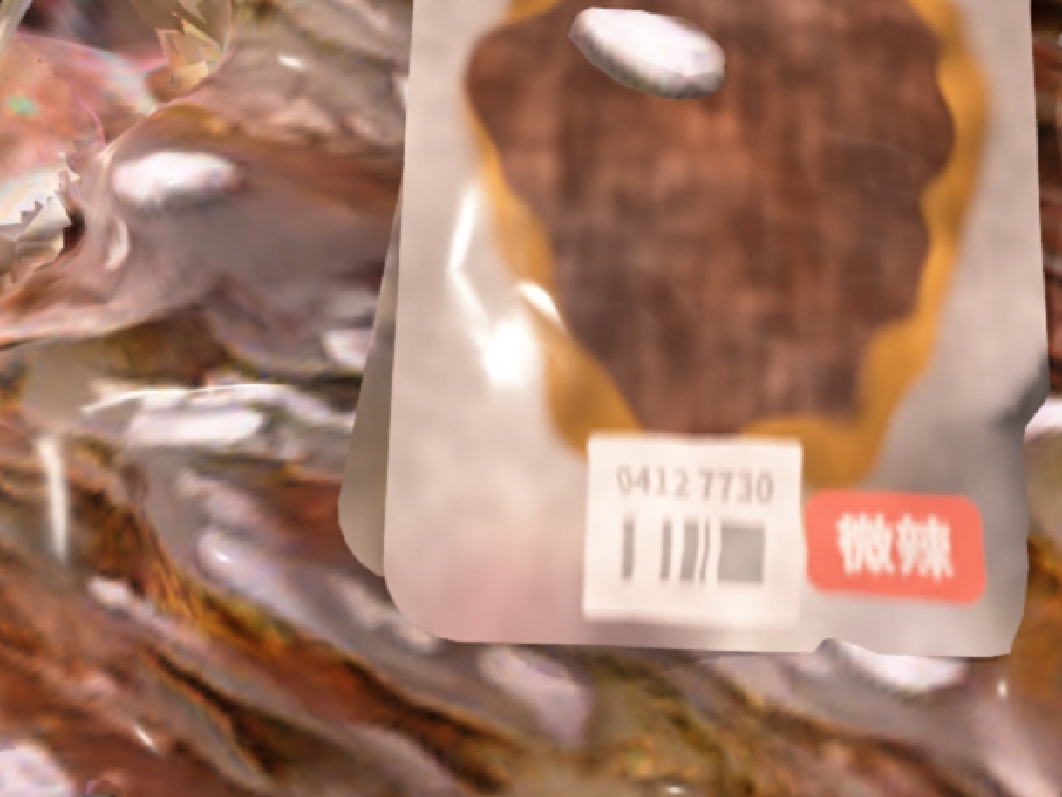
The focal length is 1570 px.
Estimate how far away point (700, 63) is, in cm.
18.2
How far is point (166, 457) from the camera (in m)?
0.192
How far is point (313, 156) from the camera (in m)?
0.195
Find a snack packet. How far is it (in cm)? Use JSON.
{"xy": [565, 452], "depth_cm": 17.4}
